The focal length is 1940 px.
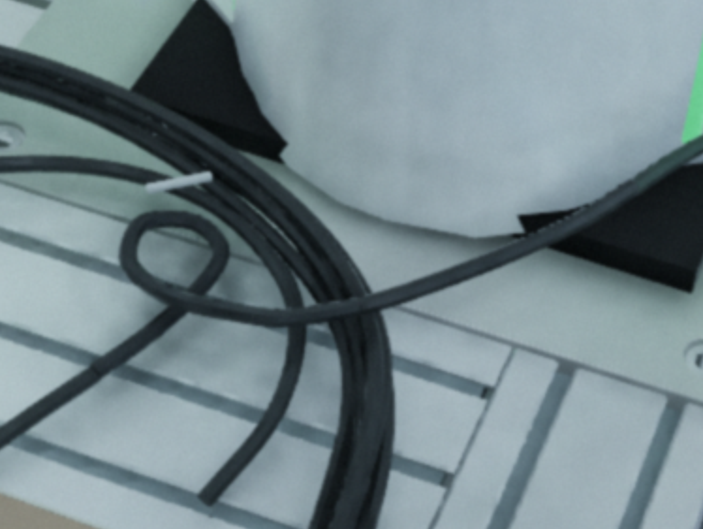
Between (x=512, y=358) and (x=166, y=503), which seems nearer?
(x=166, y=503)

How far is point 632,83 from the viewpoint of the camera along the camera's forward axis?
512mm

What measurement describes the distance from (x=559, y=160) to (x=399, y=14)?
0.204 feet

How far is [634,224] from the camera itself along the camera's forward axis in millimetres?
526

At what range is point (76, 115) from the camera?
1.780 feet

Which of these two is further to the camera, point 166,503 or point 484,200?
point 484,200

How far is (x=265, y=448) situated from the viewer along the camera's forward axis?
48.8 centimetres

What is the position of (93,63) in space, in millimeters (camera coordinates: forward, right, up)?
(579, -77, 60)

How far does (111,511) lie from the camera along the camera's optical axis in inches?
18.71

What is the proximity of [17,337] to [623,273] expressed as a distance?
16.3 cm

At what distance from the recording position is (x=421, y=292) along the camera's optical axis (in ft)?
1.563

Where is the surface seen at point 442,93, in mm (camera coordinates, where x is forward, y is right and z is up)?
(507, 24, 45)

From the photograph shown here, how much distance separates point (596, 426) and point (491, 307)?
4.5 cm

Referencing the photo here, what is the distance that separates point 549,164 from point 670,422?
0.077 meters

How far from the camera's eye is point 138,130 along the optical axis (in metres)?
0.535

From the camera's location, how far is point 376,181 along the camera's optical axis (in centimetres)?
53.0

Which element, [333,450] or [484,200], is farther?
[484,200]

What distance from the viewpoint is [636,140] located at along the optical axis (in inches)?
20.69

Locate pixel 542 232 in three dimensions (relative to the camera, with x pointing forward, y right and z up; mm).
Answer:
(484, 48, 8)

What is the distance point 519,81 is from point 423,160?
3.6 cm

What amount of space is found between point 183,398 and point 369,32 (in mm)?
106
